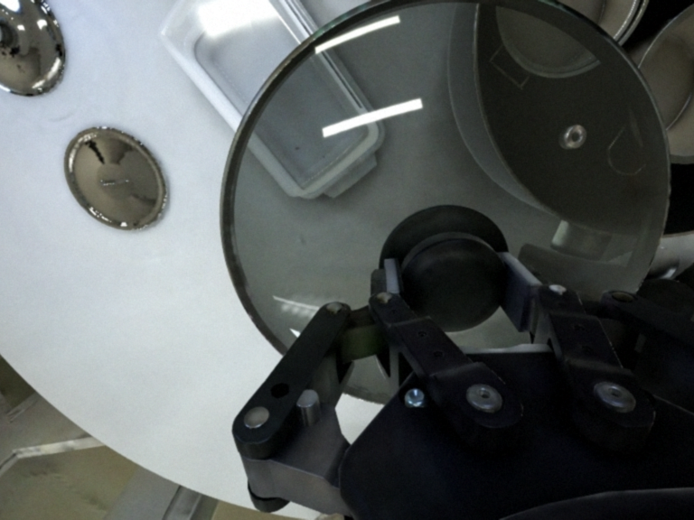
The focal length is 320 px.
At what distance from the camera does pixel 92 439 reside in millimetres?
1064

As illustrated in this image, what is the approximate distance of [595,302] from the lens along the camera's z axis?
0.368ft

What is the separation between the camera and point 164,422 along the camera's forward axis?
446 millimetres

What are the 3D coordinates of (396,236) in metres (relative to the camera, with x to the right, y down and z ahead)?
(0.024, -0.011, 0.156)

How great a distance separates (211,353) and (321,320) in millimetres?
339

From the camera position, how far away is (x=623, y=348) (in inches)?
4.12

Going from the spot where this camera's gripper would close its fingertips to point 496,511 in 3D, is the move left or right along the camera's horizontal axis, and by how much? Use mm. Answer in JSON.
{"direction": "left", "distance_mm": 24}

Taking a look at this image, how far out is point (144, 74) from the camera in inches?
11.35

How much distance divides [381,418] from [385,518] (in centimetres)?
2.0

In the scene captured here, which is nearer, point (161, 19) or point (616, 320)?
point (616, 320)

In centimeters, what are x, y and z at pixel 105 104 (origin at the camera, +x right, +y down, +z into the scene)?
(-21.7, -14.1, 30.0)

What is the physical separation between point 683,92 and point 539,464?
355 mm

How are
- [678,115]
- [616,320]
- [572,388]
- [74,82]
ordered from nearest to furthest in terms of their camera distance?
[572,388] < [616,320] < [678,115] < [74,82]

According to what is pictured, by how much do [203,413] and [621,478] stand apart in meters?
0.476

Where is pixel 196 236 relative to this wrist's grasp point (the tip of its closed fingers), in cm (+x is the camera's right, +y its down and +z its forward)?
(-20.4, -2.9, 17.8)

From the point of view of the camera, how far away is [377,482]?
6.0 cm

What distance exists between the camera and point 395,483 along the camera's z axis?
0.060 meters

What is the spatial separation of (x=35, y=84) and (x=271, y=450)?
0.392m

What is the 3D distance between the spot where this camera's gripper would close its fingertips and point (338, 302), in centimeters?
7.0

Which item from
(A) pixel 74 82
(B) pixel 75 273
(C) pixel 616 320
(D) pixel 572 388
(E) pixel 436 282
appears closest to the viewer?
(D) pixel 572 388

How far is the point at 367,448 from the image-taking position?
0.067 m

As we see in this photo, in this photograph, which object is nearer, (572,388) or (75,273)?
(572,388)

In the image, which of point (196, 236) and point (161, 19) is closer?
point (161, 19)

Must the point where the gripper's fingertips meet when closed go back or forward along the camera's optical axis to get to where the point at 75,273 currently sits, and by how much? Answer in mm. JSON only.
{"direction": "forward", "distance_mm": 205}

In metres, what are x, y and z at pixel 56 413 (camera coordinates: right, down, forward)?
(-1.073, 0.572, 1.236)

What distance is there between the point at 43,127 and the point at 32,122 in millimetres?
11

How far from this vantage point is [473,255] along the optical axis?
132 millimetres
